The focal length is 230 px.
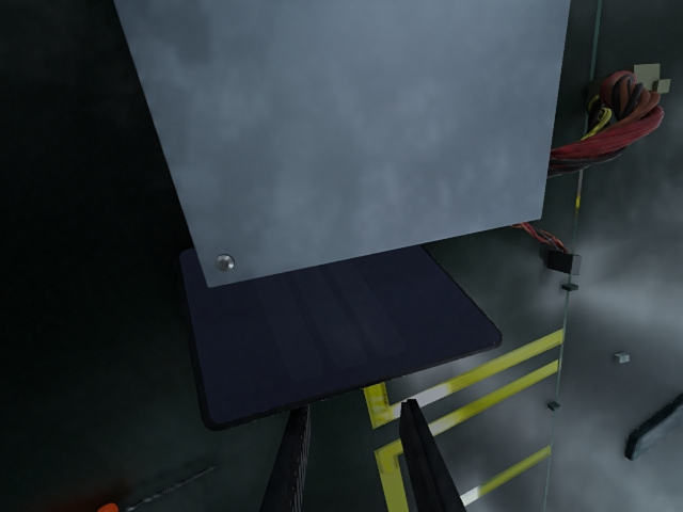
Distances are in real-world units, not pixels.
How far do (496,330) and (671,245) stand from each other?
38.3cm

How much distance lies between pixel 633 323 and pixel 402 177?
475 mm

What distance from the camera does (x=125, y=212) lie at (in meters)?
0.131

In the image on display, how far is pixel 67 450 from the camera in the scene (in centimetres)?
15.6

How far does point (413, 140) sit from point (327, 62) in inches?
1.39

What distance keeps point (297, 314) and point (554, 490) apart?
0.605 meters

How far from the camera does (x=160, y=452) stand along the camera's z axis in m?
0.176

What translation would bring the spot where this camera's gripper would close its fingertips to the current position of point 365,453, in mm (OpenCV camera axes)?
(19, 129, 124)

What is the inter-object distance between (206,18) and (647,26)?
1.181 ft

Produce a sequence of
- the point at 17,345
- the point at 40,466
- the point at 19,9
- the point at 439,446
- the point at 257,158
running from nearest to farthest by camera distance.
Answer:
the point at 257,158 < the point at 19,9 < the point at 17,345 < the point at 40,466 < the point at 439,446

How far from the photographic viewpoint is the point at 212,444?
0.610ft

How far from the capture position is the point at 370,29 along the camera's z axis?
0.215ft

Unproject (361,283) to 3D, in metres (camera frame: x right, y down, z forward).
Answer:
(0.012, 0.017, 0.138)

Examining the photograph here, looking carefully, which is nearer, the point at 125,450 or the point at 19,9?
the point at 19,9

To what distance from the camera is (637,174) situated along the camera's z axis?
0.242 m

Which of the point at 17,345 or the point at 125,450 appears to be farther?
the point at 125,450

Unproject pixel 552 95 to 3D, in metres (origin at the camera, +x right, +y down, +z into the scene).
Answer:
(0.082, -0.062, 0.088)

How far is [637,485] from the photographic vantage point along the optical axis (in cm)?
50.4

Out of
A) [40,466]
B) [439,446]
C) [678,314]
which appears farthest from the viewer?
[678,314]

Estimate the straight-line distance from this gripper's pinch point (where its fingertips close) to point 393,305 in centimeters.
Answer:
5.9

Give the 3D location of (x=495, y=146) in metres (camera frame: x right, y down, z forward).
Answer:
(0.059, -0.042, 0.087)

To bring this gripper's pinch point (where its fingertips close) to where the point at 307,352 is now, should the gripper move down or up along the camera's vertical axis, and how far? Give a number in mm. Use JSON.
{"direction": "up", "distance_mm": 32}

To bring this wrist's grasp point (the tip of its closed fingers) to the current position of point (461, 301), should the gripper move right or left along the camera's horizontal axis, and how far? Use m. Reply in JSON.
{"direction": "right", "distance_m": 0.067}

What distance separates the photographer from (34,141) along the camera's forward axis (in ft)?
0.374

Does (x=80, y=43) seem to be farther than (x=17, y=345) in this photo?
No

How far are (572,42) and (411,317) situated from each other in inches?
10.16

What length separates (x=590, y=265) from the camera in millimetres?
259
